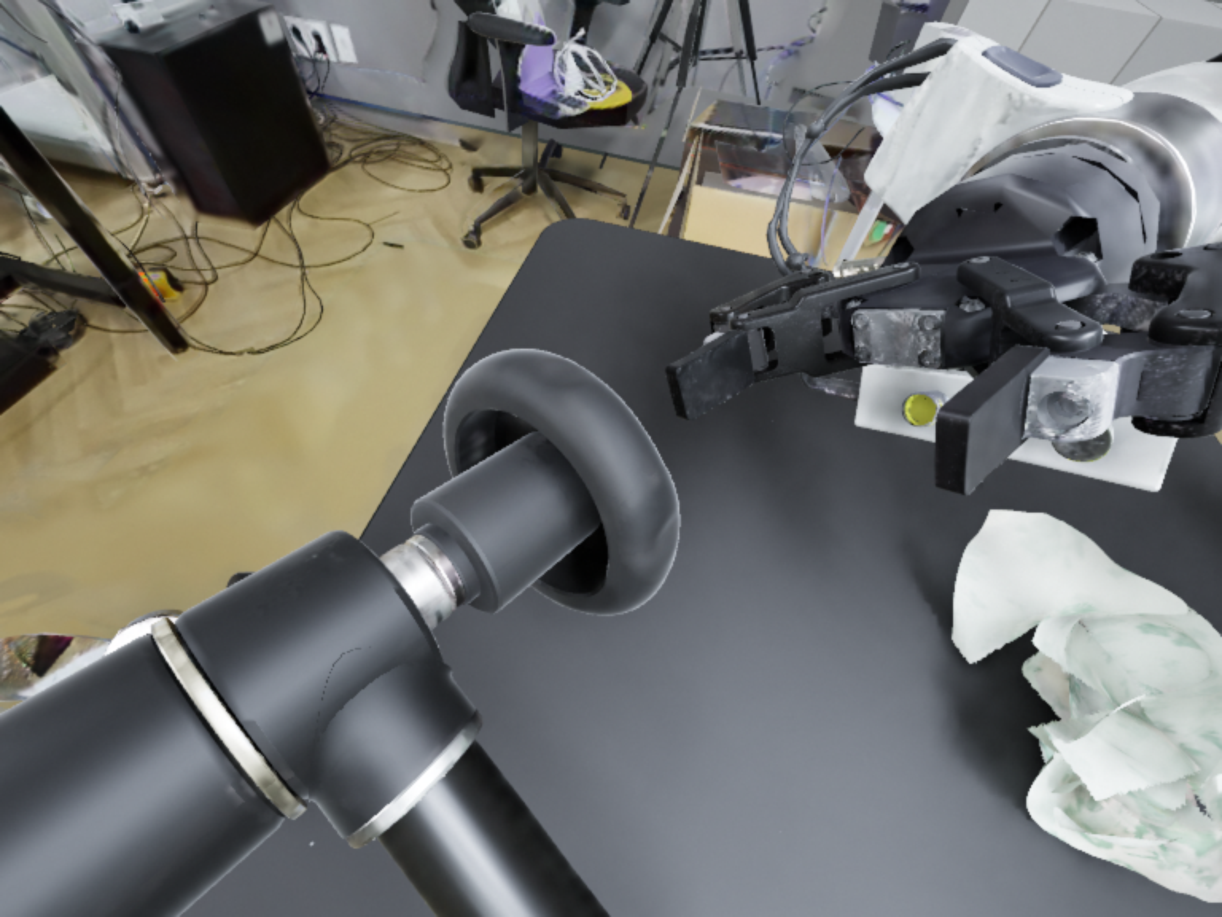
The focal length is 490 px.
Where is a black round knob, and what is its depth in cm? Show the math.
Pixel: (517, 473)
Edge pixels: (523, 590), (596, 376)
Apparent size = √((596 - 523)² + (590 - 376)²) = 226 px
Real size ≈ 4.9 cm
Depth = focal length × real size / apparent size = 490 × 4.9 / 226 = 10.6 cm
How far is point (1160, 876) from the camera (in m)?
0.238
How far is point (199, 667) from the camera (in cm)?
6.8
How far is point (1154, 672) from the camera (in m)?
0.271
